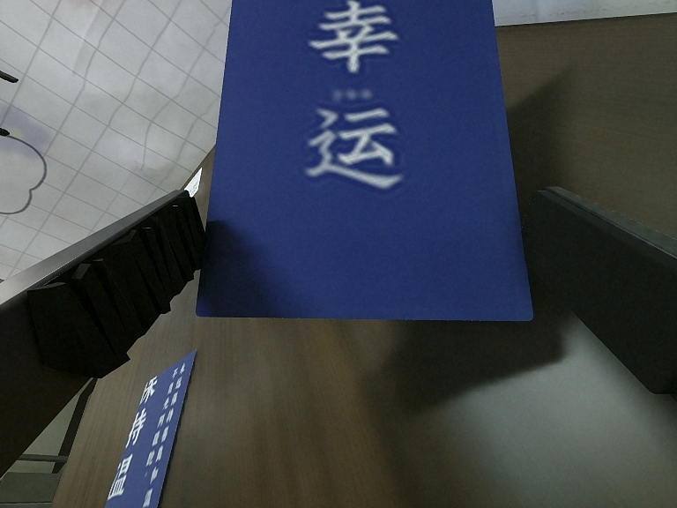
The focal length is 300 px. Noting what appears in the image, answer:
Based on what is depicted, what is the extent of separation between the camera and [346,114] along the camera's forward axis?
9.6 cm

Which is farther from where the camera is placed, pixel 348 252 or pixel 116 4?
pixel 116 4

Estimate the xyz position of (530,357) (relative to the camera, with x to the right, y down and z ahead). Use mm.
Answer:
(61, 33, 95)

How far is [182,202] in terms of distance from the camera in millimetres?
77

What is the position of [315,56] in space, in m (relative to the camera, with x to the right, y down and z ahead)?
(-0.008, -0.068, 0.102)

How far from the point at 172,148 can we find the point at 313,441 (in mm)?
821

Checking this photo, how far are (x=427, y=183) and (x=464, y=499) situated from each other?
0.095m

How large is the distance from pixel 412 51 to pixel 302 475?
0.566 feet

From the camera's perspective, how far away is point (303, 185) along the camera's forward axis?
9.1 cm

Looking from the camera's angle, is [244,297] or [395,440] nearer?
[244,297]

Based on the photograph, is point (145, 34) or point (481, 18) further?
point (145, 34)

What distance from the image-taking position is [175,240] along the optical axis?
0.074 meters

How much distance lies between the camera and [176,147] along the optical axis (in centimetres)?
75.4

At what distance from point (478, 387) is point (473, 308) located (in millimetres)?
38

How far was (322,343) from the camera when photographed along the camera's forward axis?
6.31 inches

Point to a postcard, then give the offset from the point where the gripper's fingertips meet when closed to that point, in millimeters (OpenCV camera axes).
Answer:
[403,142], offset (14, -26, 7)

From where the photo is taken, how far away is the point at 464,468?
92mm

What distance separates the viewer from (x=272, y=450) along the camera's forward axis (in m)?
0.147
